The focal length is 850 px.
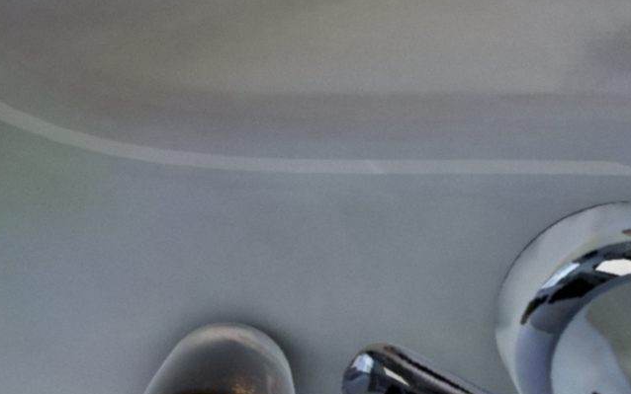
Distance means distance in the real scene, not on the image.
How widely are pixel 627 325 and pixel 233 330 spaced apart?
78 millimetres

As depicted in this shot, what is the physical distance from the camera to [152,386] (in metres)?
0.162

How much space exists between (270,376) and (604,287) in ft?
0.214

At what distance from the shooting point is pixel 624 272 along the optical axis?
15.6 centimetres

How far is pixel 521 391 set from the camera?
6.63 inches

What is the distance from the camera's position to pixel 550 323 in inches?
6.30

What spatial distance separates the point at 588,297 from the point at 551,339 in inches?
0.45

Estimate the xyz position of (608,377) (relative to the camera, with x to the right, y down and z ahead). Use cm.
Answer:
(5.0, 3.1, 14.2)

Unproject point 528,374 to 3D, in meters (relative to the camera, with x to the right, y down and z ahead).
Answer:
(0.042, 0.035, 0.165)

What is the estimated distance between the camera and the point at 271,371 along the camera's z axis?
0.544 ft

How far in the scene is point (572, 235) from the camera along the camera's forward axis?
164 millimetres

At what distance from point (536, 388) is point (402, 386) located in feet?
0.259

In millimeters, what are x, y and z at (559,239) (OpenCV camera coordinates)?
(48, 8, 166)

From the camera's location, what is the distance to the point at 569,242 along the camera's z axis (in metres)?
0.163

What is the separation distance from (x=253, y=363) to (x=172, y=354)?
1.9 cm

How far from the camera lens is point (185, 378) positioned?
0.513 ft

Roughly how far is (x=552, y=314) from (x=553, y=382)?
1.3 centimetres

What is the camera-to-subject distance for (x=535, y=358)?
0.163 m
